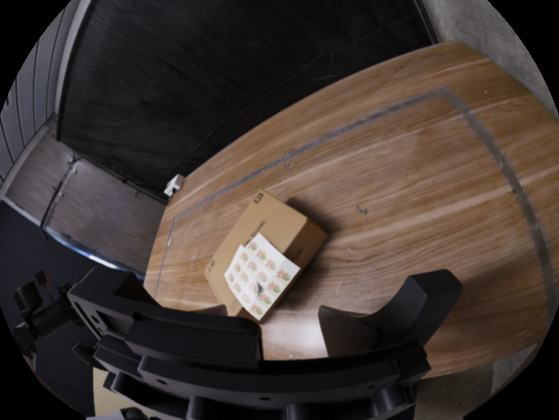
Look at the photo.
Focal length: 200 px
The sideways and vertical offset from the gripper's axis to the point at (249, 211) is 0.047 m to the left and 0.017 m down.
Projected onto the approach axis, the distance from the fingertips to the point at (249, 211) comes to 0.246 m.
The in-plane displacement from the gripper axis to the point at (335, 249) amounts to 0.099 m to the right and 0.047 m down.
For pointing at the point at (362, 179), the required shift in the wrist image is up.
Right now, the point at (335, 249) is 0.193 m from the gripper tips.
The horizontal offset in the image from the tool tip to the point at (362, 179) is 0.158 m to the right.
